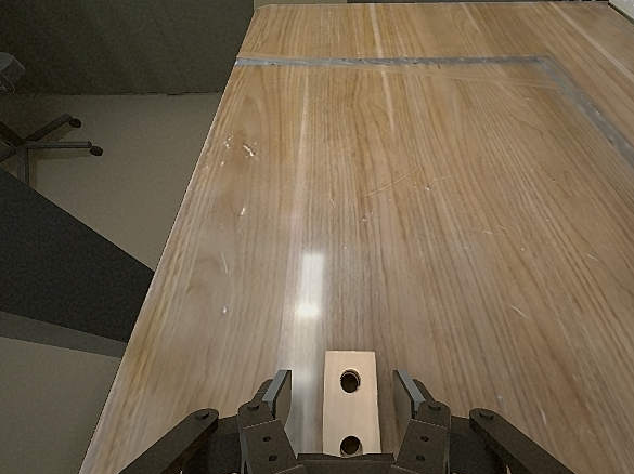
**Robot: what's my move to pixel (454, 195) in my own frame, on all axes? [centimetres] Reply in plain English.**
The displacement from the fingertips to pixel (454, 195) in the end-effector frame is 11.1 centimeters right, 13.4 centimeters up and 9.4 centimeters forward.

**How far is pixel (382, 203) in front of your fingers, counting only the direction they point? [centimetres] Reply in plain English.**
Along where the gripper points, the separation between its tips and pixel (382, 203) is 9.0 centimeters.

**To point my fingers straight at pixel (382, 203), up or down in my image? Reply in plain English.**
In the gripper's camera frame, the direction toward pixel (382, 203) is up.

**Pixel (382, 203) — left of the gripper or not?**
No

